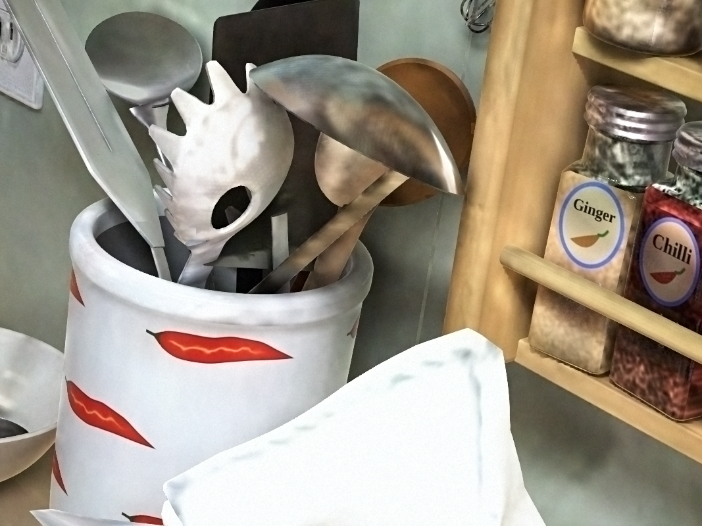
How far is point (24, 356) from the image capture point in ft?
3.551

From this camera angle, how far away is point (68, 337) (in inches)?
36.46

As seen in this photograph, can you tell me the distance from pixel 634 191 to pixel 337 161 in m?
0.143

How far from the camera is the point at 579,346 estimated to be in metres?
0.772

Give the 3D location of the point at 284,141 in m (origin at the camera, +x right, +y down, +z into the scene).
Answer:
(-0.027, -0.049, 0.800)

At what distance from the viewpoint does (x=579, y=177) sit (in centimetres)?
75.8

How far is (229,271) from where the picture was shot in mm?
998

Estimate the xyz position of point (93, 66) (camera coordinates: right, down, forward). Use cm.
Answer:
(-12.8, -9.8, 98.4)

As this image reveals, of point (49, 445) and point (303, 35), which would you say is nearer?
point (303, 35)

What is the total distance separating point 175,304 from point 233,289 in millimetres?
139

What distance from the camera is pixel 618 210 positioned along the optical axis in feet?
2.460

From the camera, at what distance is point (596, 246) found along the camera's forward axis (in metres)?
0.759

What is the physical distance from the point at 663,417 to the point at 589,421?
0.122m

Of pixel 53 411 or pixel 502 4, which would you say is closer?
pixel 502 4

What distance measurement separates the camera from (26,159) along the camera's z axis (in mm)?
1174

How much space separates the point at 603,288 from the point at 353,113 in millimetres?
115

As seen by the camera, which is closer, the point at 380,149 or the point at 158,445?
the point at 380,149

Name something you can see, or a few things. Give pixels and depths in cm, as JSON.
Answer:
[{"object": "large spoon", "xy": [406, 127], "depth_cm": 73.2}, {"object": "pasta server", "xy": [251, 127], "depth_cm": 78.7}]
